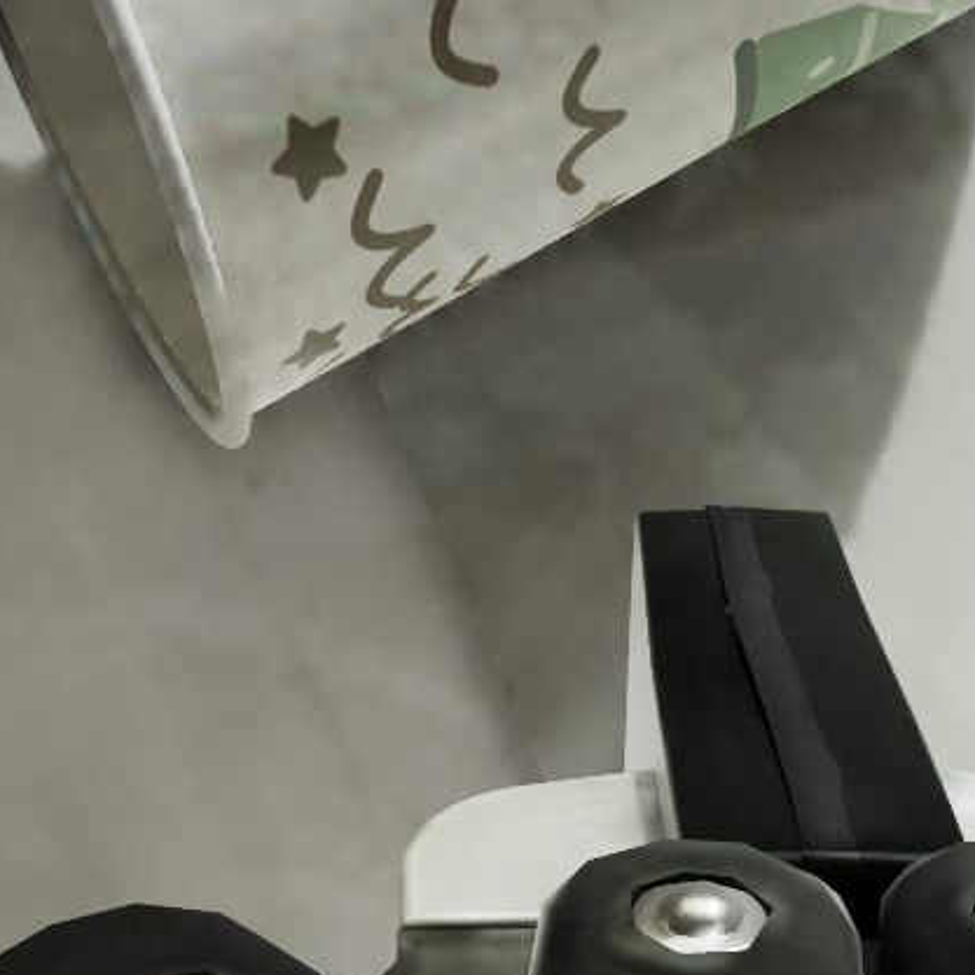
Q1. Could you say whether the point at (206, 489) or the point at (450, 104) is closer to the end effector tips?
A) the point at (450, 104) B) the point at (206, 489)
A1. A) the point at (450, 104)

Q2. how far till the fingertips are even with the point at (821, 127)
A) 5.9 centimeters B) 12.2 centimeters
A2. B) 12.2 centimeters

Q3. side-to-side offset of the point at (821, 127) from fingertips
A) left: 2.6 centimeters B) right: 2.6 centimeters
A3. B) right: 2.6 centimeters

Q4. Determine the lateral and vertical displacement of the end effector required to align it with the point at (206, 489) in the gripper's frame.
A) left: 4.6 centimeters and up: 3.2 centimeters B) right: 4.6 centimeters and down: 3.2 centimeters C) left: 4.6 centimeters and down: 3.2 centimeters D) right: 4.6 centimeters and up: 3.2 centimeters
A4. C) left: 4.6 centimeters and down: 3.2 centimeters

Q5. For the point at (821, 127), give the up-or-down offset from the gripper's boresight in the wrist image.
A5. up: 0.5 centimeters

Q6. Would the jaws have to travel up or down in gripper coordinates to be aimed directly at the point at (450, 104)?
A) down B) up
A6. B) up

